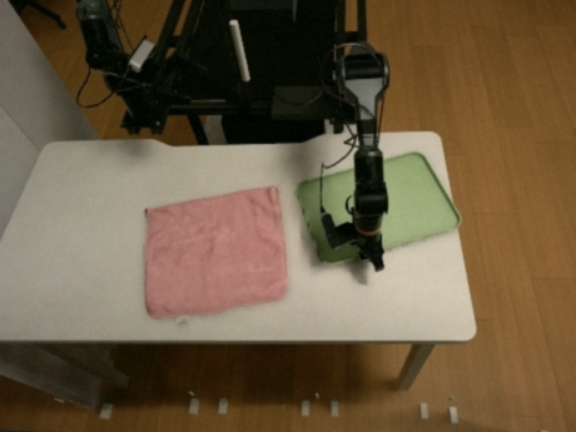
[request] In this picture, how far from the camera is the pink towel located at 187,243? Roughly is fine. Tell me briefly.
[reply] About 1.1 meters.
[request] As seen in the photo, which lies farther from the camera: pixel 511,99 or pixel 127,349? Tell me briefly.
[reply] Looks like pixel 511,99.
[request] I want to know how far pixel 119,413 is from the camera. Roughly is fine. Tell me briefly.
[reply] Maybe 1.7 meters.
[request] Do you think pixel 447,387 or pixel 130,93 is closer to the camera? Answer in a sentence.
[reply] Pixel 130,93 is closer to the camera.
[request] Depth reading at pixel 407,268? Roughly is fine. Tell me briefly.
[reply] 1.0 meters.
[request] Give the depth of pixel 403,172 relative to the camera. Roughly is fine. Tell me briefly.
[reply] Approximately 1.2 meters.
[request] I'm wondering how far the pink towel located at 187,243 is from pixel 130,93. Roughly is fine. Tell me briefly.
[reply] About 0.5 meters, straight-line.
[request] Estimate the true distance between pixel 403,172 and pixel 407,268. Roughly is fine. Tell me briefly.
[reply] 0.3 meters
